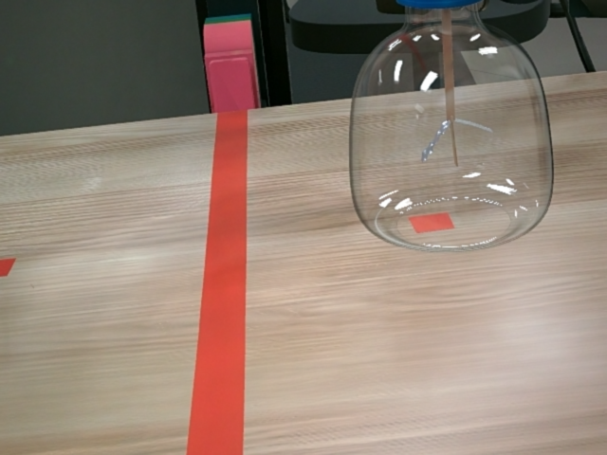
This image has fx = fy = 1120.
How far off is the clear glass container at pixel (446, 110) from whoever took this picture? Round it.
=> 19 inches or so.
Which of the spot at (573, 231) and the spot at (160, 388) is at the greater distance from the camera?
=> The spot at (573, 231) is further away.
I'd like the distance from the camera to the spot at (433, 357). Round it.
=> Depth: 17 inches.
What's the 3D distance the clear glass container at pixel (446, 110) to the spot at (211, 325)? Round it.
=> I'd say 5 inches.
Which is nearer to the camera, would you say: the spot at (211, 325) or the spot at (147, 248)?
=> I'd say the spot at (211, 325).
